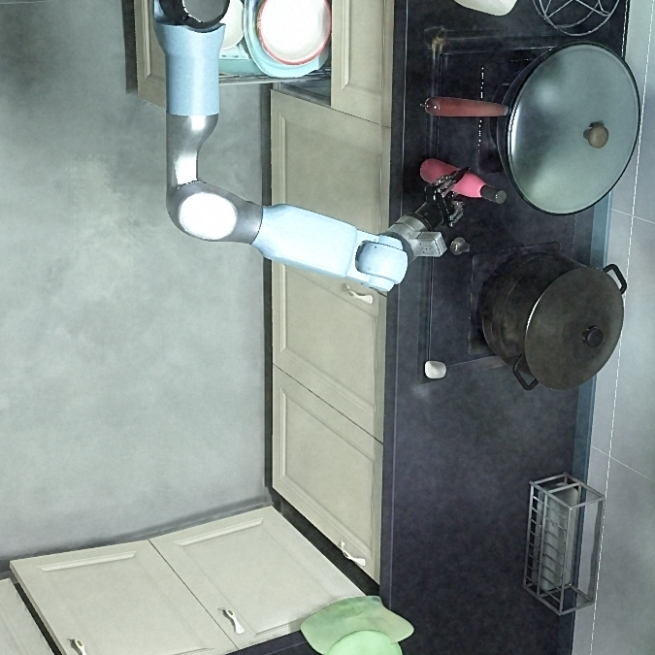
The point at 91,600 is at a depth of 9 ft.
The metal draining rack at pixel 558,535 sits 10 ft from the camera.
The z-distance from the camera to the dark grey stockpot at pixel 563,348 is 8 ft.
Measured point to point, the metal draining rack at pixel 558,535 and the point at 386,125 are 4 ft apart.
